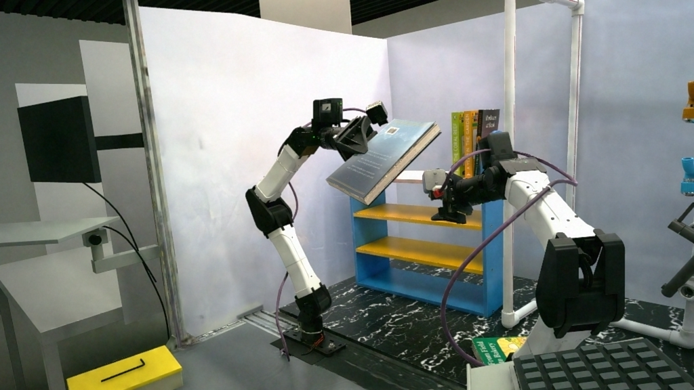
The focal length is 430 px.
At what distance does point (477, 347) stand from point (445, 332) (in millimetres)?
482

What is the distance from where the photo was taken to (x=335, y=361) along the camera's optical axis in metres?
1.10

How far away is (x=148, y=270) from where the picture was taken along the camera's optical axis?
1.19 m

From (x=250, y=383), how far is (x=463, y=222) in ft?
2.06

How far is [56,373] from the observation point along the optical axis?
1444mm

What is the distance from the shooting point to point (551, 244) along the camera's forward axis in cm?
56.8

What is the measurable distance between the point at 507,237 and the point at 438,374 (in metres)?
0.40

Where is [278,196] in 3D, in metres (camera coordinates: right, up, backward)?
(-0.191, -0.005, -1.202)

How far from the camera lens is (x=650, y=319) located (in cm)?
119.5

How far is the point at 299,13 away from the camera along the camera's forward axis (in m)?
2.19

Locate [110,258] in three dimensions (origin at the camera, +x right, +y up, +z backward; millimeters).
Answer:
(-614, -164, -1123)

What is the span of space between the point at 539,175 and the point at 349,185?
0.34 m

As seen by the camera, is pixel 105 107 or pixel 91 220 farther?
pixel 105 107

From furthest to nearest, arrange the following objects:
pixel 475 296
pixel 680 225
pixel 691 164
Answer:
pixel 475 296, pixel 680 225, pixel 691 164

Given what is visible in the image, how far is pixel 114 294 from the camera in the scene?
170.6cm

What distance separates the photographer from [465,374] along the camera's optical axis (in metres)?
1.00

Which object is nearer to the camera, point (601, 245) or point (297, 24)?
point (601, 245)
